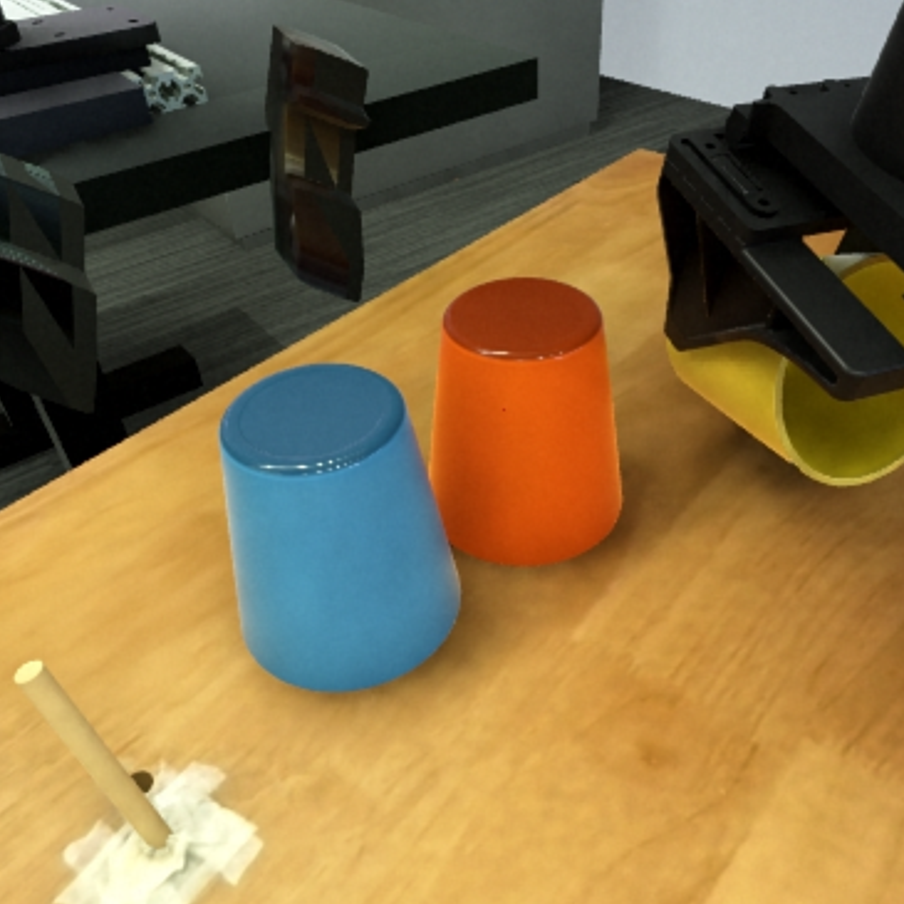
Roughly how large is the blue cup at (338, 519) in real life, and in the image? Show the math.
Real size: about 10.2 cm
Edge pixels: (318, 364), (361, 688)
Size in pixels = sqrt((361 - 318)^2 + (688 - 364)^2) = 327 px
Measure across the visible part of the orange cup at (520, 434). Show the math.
Real size: about 10.4 cm
Edge pixels: (506, 277), (532, 566)
Size in pixels = sqrt((532 - 506)^2 + (566 - 277)^2) = 290 px
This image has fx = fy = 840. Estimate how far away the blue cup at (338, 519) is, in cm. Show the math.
Depth = focal length * real size / size in pixels = 840 * 10.2 / 327 = 26.2 cm
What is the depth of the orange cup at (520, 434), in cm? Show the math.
Depth = focal length * real size / size in pixels = 840 * 10.4 / 290 = 30.1 cm
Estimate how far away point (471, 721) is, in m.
0.258
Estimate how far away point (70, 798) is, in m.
0.244
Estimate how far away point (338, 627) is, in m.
0.252
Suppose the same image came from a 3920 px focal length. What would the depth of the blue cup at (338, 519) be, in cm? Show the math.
Depth = focal length * real size / size in pixels = 3920 * 10.2 / 327 = 122.3 cm
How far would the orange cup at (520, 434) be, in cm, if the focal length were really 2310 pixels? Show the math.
Depth = focal length * real size / size in pixels = 2310 * 10.4 / 290 = 82.8 cm
